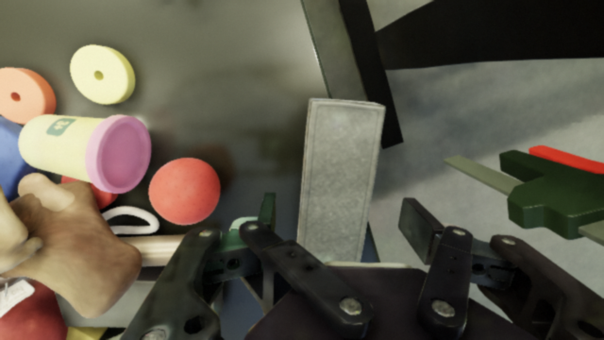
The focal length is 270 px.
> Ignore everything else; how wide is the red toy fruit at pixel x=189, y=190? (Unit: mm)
A grasp on the red toy fruit at pixel x=189, y=190 requires a jaw opening of about 44 mm.
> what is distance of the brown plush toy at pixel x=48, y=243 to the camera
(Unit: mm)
Judging by eye, the brown plush toy at pixel x=48, y=243 is 166 mm from the camera.
